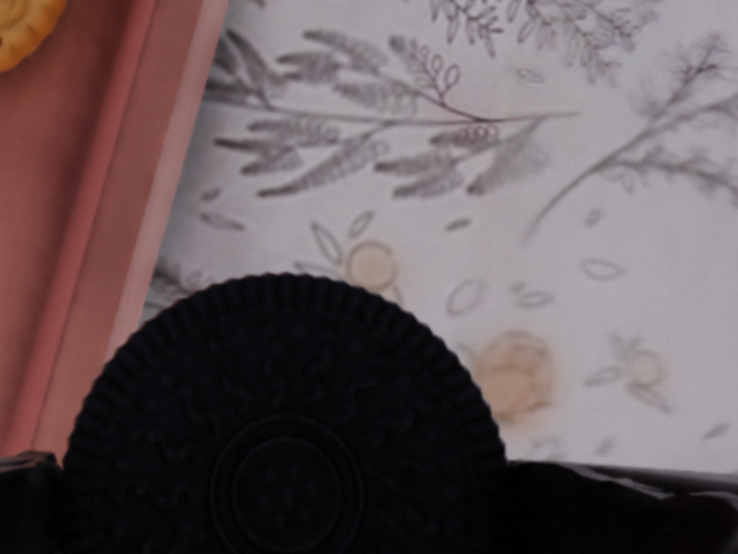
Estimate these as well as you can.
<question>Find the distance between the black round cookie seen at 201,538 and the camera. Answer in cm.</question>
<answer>10.1 cm</answer>
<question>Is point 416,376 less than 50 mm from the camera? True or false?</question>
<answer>False</answer>
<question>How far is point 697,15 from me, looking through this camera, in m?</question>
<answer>0.227 m</answer>
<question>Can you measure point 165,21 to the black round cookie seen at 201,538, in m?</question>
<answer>0.096 m</answer>
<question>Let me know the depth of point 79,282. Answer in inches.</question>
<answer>6.5 in</answer>
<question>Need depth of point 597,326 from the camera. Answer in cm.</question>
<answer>22.6 cm</answer>
